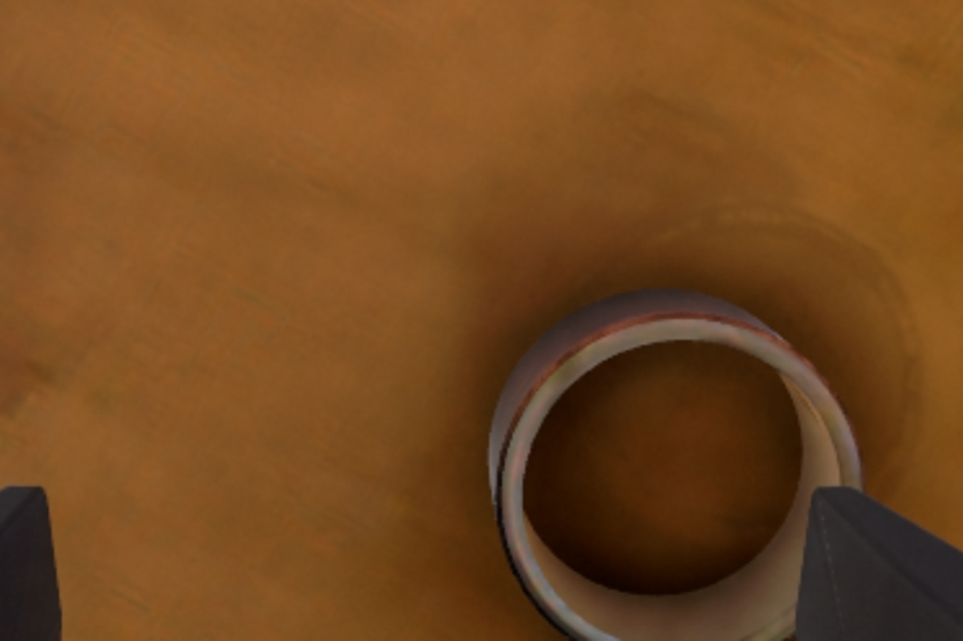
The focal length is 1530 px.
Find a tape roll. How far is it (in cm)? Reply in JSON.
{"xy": [560, 590], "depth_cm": 18.0}
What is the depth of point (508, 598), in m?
0.195
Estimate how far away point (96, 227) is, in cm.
19.1
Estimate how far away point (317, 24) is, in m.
0.189
